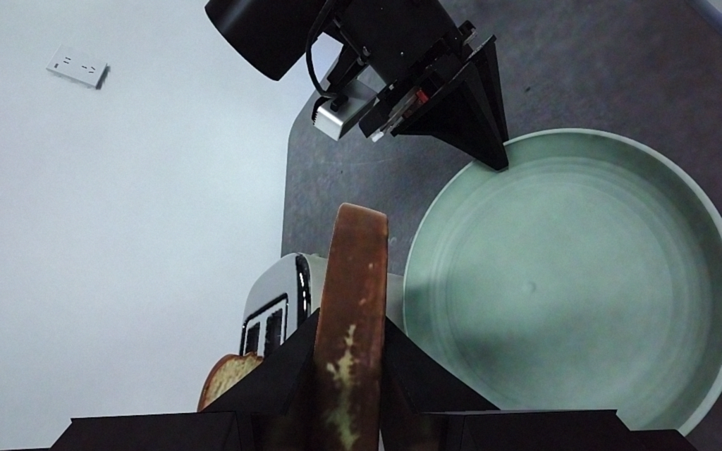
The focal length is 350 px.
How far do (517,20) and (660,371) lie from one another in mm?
394

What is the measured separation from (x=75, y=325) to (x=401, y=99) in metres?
0.659

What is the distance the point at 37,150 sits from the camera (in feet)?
2.145

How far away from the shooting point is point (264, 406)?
0.221ft

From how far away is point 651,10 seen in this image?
0.937 ft

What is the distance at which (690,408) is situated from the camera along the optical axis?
0.461ft

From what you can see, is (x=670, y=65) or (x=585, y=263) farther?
(x=670, y=65)

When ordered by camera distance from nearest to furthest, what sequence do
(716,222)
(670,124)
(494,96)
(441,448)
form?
(441,448), (716,222), (494,96), (670,124)

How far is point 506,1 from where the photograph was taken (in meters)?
0.427

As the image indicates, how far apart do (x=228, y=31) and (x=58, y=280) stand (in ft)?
1.990

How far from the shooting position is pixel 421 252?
29.8cm

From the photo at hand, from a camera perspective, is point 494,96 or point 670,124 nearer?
point 494,96

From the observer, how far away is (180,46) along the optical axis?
38.27 inches

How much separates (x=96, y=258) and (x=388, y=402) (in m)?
0.731

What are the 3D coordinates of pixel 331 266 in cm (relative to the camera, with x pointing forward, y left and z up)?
(10.1, 0.9, -1.2)

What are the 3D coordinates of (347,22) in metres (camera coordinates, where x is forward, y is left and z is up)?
(0.217, 0.009, 0.127)

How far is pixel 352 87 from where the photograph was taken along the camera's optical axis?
0.953 ft

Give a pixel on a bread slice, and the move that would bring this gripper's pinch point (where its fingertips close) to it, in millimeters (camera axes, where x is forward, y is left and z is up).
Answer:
[361,246], offset (-17, -5, 27)
